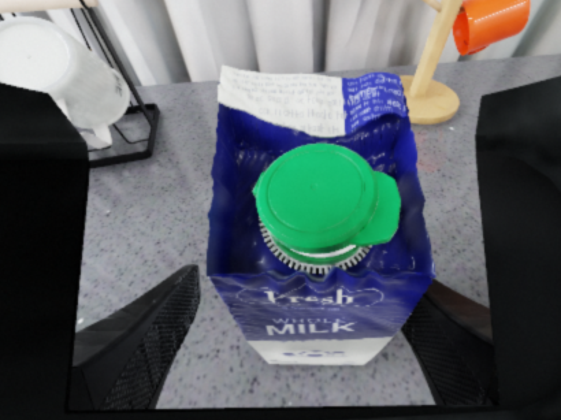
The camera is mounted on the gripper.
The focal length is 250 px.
[INFO] alignment offset from the gripper axis to the orange mug located at (509,4): 27.0 cm to the right, 20.8 cm up
[INFO] the black wire cup rack located at (2,4) sideways correction: 27.7 cm to the left
[INFO] shift to point the fingers at the wooden mug tree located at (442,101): 24.9 cm to the right, 9.7 cm up
[INFO] the black wire cup rack located at (2,4) vertical displacement from end effector boresight, wrist camera: 18.3 cm up
[INFO] the wooden mug tree distance along gripper axis: 30.3 cm
